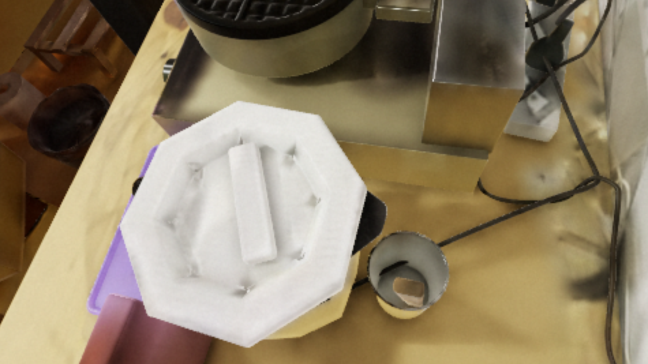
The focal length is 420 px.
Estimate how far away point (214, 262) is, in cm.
23.4
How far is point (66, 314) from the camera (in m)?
0.443
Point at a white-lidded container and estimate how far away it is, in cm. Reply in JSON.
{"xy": [250, 266], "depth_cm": 23.0}
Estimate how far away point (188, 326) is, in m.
0.210
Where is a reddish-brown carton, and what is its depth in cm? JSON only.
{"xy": [139, 359], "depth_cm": 29.9}
